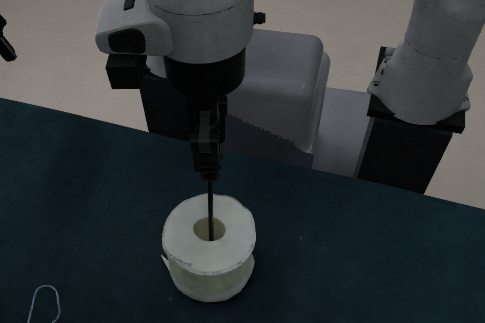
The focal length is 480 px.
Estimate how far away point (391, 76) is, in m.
0.880
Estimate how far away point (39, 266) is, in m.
0.757
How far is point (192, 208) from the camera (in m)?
0.686
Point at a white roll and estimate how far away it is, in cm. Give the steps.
Position in the image: (231, 245)
Edges: (162, 245), (253, 249)
Size in pixels = sqrt((253 - 162)^2 + (249 - 245)^2) = 91 px
Real size ≈ 12.3 cm
Distance from the camera = focal length * real size / size in pixels = 480 * 12.3 / 91 = 64.9 cm
